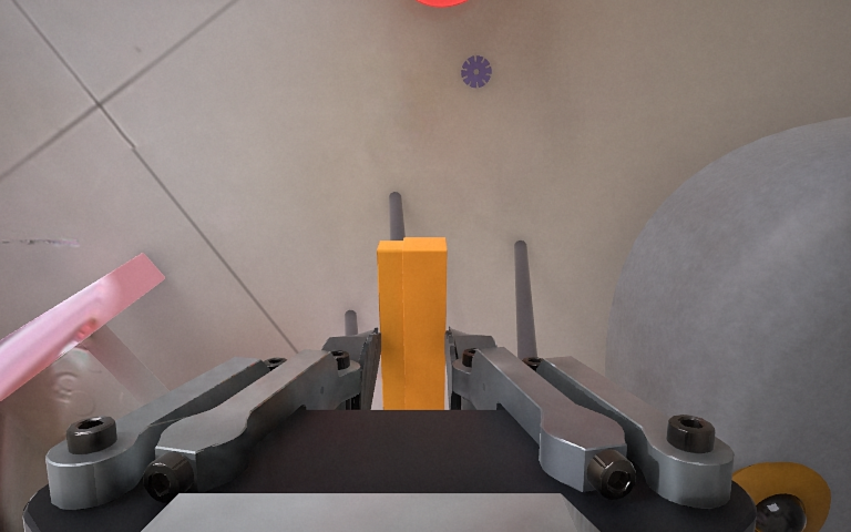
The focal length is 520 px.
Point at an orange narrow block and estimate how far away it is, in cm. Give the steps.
Pixel: (403, 382)
Endpoints: (380, 323), (446, 323)
Apparent size = 446 − 380 = 66 px
Actual size ≈ 2.2 cm
Depth = focal length × actual size ÷ apparent size = 520 × 2.2 ÷ 66 = 17.3 cm
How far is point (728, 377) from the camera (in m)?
0.397
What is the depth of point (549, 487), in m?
0.068
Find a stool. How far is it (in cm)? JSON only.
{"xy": [523, 294], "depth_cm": 49.2}
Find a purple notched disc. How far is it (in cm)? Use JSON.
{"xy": [475, 78], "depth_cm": 56.8}
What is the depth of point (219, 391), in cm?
8.8
